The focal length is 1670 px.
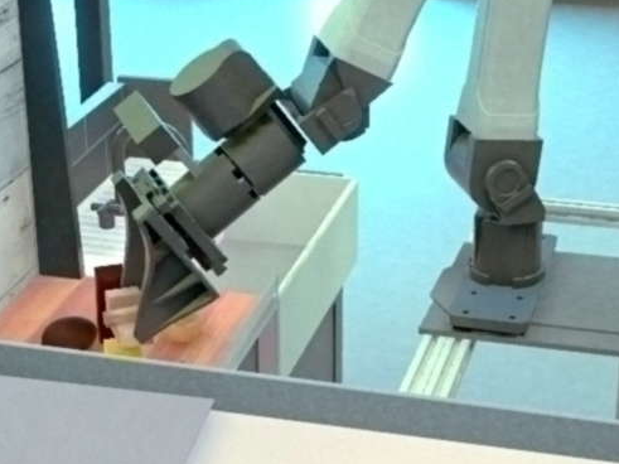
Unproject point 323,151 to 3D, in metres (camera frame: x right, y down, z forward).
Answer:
(0.011, -0.065, 1.369)

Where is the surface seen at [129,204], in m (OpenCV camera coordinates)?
(-0.152, -0.023, 1.415)

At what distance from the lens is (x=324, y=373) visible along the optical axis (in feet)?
6.500

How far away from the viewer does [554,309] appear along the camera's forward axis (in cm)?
146.0

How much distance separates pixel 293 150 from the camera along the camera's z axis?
1.376 meters

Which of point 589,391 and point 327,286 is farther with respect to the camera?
point 589,391

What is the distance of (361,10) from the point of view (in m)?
1.349

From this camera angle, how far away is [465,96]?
4.715 ft

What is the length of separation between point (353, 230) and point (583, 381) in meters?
0.810

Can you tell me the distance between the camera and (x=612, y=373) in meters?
2.657

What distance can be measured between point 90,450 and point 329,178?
0.967 m

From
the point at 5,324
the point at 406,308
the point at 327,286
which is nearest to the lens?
the point at 5,324

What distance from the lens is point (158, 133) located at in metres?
1.315

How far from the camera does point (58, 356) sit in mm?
1151

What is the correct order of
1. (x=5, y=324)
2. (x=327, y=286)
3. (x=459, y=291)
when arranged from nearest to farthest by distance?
(x=459, y=291), (x=5, y=324), (x=327, y=286)

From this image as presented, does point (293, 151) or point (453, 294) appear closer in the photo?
point (293, 151)

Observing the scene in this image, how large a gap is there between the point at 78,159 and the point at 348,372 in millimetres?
910

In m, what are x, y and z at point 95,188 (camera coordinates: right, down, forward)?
(-0.246, -0.050, 1.925)

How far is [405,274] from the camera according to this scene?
301.3cm

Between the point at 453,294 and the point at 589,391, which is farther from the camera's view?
the point at 589,391

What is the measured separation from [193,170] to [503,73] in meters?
0.271

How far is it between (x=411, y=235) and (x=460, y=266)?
163.3 centimetres

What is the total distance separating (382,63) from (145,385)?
36.7 centimetres
